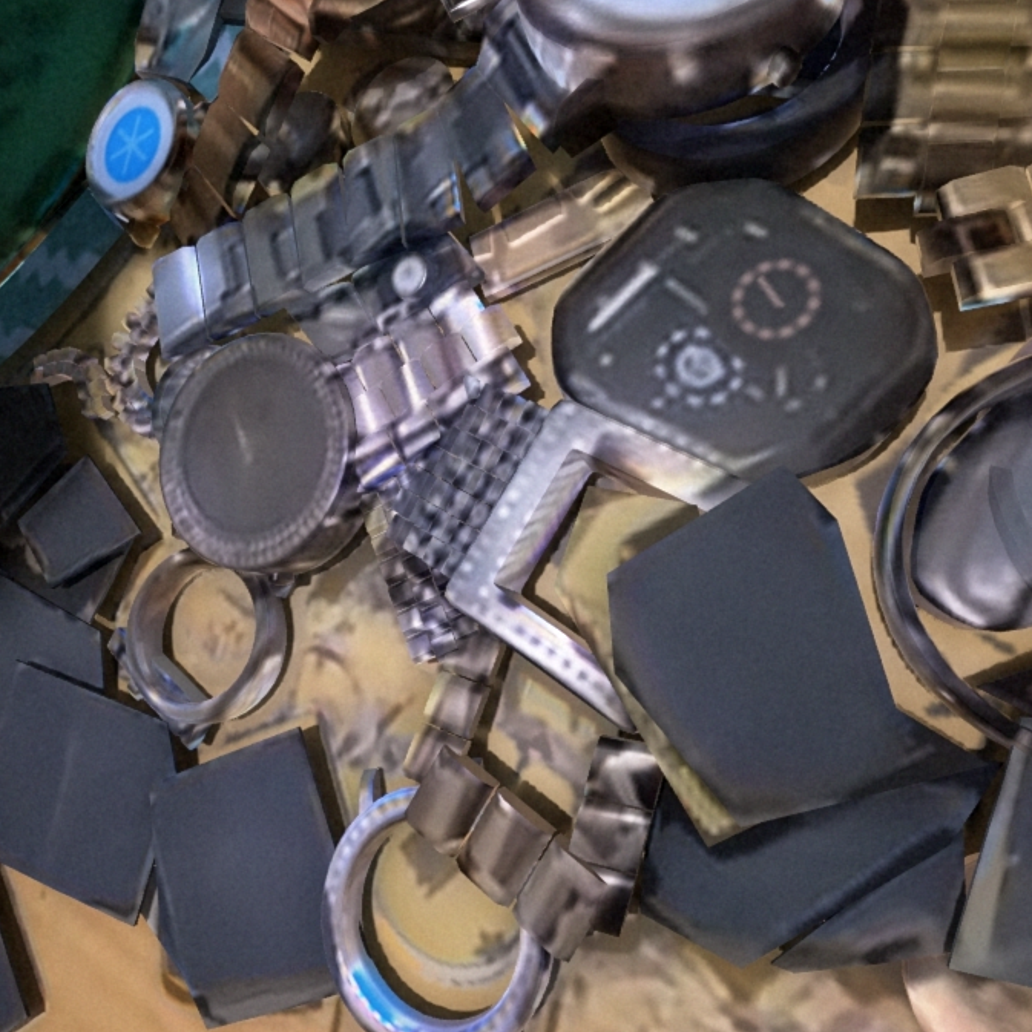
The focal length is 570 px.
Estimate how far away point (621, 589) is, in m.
0.069
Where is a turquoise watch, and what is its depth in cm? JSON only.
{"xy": [152, 137], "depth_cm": 11.9}
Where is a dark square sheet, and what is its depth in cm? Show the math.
Position in the image: (261, 894)
Edge pixels: (211, 759), (285, 1009)
Size in pixels = sqrt((285 - 211)^2 + (1009 - 759)^2) = 261 px
Actual size ≈ 4.2 cm
Depth = focal length * actual size / size in pixels = 570 * 4.2 / 261 = 9.2 cm
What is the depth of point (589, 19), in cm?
7.6
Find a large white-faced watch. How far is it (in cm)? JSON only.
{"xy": [732, 9], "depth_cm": 7.0}
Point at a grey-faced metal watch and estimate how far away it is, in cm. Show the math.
Position in the image: (295, 417)
Edge pixels: (176, 538), (469, 284)
Size in pixels = sqrt((469 - 176)^2 + (538 - 284)^2) = 388 px
Actual size ≈ 6.8 cm
Depth = focal length * actual size / size in pixels = 570 * 6.8 / 388 = 10.0 cm
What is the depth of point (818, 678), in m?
0.065
